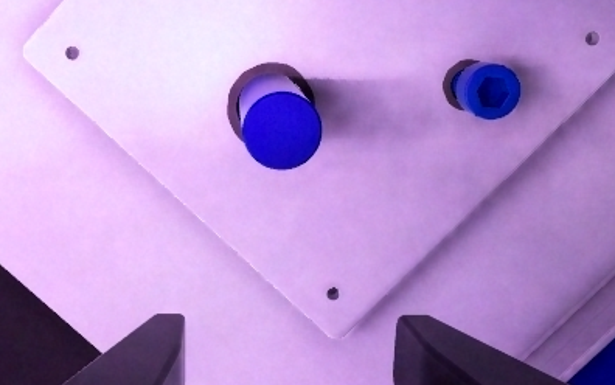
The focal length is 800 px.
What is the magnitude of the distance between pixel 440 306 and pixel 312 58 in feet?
0.254

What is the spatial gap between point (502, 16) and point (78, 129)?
0.110m

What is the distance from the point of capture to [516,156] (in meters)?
0.208

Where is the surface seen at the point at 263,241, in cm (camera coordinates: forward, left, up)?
(20.7, 1.2, -1.2)

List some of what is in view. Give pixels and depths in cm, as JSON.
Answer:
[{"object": "small blue fastener", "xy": [479, 87], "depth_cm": 18.9}, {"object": "blue peg", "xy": [281, 107], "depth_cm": 15.9}]

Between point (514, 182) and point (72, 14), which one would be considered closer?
point (72, 14)

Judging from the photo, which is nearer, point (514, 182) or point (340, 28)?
point (340, 28)

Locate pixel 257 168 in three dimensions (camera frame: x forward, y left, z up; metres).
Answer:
(0.202, 0.013, 0.006)

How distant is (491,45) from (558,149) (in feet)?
0.119

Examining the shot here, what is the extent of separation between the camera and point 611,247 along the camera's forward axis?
226 mm

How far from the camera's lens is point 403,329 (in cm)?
10.8

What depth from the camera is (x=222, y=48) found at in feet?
0.639

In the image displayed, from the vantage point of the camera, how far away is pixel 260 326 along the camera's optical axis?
0.726 ft

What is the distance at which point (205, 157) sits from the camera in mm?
200

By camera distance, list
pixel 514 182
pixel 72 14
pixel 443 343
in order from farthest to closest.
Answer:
pixel 514 182, pixel 72 14, pixel 443 343

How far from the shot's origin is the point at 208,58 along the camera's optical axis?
19.5 cm

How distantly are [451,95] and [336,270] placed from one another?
0.053 m

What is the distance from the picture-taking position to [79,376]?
0.269 feet
